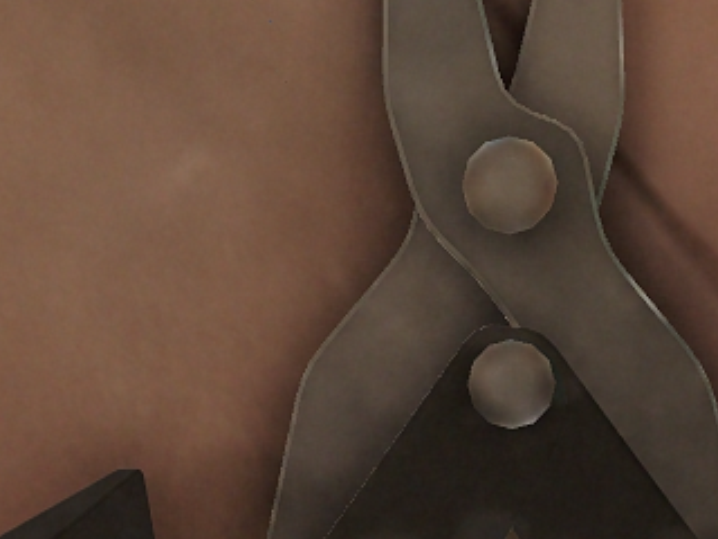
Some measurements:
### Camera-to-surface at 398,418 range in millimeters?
117 mm, roughly.

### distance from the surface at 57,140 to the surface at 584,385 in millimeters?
Roughly 81 mm in a straight line.

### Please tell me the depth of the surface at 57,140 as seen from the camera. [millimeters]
Estimated at 131 mm.

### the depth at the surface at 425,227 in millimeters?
Maybe 118 mm.

